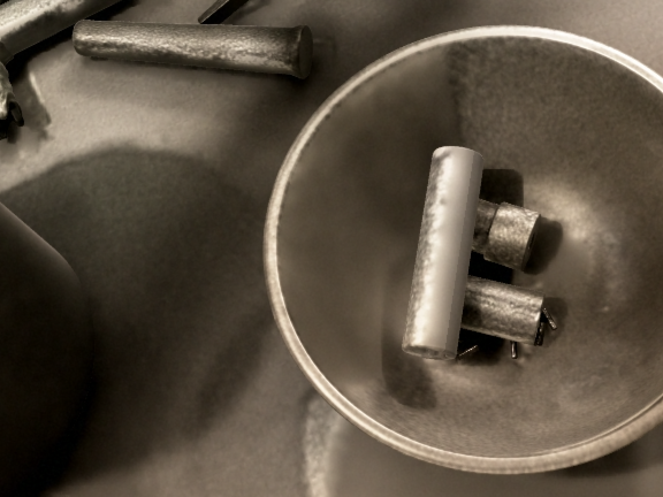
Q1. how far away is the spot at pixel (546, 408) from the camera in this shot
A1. I'd say 44.3 cm.

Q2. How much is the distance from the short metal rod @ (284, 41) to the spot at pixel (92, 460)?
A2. Roughly 23.1 cm in a straight line.

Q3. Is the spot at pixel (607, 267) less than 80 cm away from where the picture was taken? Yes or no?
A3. yes

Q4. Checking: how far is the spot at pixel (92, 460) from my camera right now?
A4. Depth: 48.9 cm.

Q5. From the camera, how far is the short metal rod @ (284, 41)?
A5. Estimated at 52.6 cm.

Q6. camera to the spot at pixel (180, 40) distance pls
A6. Estimated at 54.1 cm.

